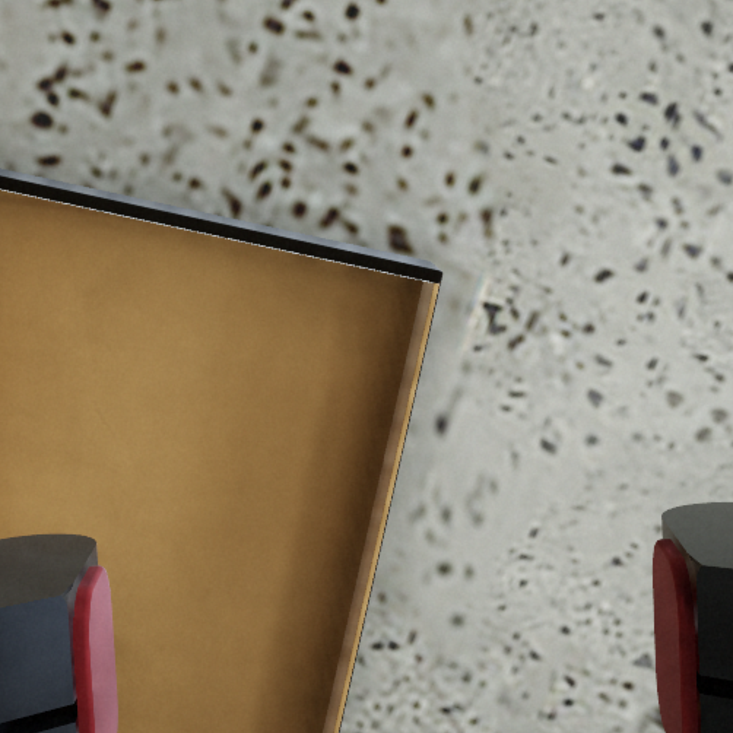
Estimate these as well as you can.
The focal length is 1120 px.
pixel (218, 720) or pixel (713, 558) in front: Pixel (713, 558).
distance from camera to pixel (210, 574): 13.1 inches.
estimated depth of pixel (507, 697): 13.5 inches.
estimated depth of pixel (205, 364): 12.8 inches.
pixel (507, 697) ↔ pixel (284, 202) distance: 6.4 inches.
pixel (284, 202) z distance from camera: 12.6 inches.
